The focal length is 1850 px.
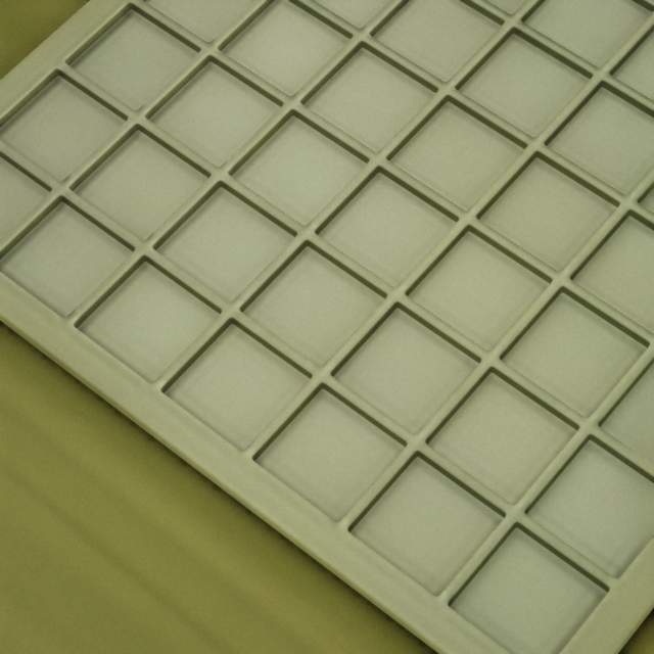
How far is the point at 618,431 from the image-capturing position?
1.459ft

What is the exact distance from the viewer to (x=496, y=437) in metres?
0.445

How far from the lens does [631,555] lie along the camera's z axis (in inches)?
16.88

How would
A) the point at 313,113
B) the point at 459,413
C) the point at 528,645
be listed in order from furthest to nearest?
the point at 313,113, the point at 459,413, the point at 528,645

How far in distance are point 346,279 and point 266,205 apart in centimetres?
3.0

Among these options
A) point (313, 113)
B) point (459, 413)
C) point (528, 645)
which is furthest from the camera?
point (313, 113)

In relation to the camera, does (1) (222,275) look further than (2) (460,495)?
Yes

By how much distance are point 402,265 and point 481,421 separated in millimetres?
48

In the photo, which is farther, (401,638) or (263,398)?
(263,398)

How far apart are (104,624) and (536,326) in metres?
0.128

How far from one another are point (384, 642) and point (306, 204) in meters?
0.120

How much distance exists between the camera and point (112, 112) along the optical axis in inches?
19.57

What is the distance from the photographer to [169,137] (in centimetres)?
48.9

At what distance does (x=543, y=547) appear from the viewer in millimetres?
431

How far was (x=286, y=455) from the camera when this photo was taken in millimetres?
444

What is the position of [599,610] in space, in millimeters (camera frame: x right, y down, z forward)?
(62, 64, 419)

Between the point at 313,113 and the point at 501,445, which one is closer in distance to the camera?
the point at 501,445

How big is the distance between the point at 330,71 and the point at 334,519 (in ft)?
0.428

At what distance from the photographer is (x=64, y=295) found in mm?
469

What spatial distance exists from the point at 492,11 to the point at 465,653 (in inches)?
7.26

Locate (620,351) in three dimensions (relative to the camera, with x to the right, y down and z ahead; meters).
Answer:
(0.072, 0.006, 0.456)

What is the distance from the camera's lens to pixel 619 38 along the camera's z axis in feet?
1.655

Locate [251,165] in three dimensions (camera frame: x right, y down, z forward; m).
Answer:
(-0.020, -0.043, 0.487)
